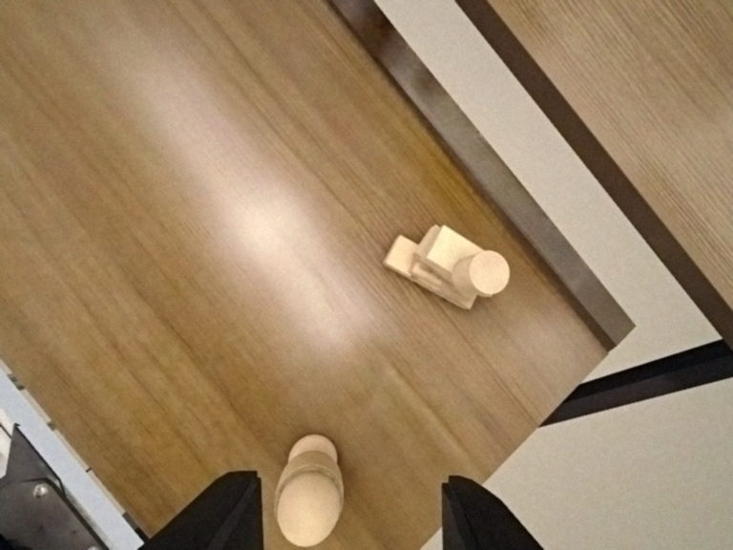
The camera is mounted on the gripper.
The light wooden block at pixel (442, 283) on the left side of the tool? No.
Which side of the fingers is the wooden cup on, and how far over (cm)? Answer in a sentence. With respect to the gripper tips, the lateral displacement of the wooden cup is 2.9 centimeters to the left.
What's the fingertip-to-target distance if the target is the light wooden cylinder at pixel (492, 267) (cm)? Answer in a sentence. The light wooden cylinder at pixel (492, 267) lies roughly 16.0 centimeters from the fingertips.
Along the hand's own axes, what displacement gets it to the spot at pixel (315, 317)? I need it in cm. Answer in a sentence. The TCP reaches the spot at pixel (315, 317) after a tool-frame translation of 4.2 centimeters to the left, 2.3 centimeters up and 18.0 centimeters forward.
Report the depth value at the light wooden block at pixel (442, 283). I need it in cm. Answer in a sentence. The light wooden block at pixel (442, 283) lies at roughly 25.5 centimeters from the camera.
